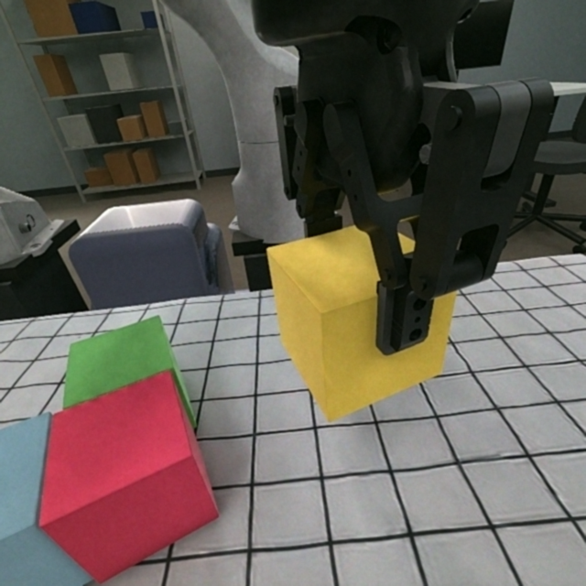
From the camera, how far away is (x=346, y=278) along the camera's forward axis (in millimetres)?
150

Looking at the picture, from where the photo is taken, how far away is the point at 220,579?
0.615 ft

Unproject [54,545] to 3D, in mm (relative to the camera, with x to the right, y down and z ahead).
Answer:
(-118, 125, 166)

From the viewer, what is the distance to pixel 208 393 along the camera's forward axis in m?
0.300

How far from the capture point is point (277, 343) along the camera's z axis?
346mm

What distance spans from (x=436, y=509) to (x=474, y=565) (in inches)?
1.19

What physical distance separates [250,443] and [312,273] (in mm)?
164

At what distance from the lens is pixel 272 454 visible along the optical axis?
24.7 centimetres

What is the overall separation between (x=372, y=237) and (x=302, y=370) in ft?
0.301

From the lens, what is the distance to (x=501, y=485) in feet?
0.706

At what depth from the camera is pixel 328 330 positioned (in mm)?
137

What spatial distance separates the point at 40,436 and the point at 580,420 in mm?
361

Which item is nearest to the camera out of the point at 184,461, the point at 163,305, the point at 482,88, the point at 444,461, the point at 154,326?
the point at 482,88

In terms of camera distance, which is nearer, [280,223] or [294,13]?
[294,13]

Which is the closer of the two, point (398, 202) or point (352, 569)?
point (398, 202)

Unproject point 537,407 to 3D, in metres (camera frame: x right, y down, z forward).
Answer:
(0.188, 0.089, 0.259)

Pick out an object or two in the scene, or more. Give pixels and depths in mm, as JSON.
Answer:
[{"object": "red cube", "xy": [127, 459], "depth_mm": 175}, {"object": "green cube", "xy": [85, 368], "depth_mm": 238}]

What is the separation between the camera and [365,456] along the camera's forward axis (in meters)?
0.239
